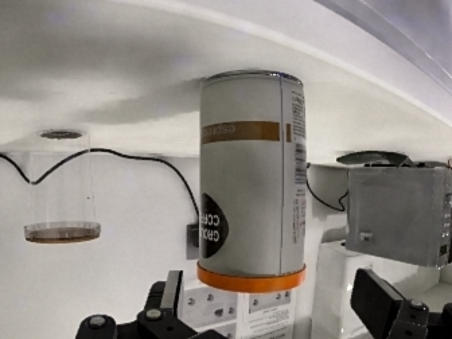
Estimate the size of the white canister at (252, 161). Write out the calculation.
Real size ≈ 12.2 cm
Opposite edges: (252, 70), (252, 277)
Size in pixels = 277 - 70 = 207 px
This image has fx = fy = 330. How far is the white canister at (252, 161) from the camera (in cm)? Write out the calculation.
Distance from the camera = focal length × real size / size in pixels = 330 × 12.2 / 207 = 19.4 cm
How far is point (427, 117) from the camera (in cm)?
24.9
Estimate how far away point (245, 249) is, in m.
0.189
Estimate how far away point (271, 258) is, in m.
0.188
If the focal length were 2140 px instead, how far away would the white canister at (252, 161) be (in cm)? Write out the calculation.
Distance from the camera = focal length × real size / size in pixels = 2140 × 12.2 / 207 = 126.1 cm
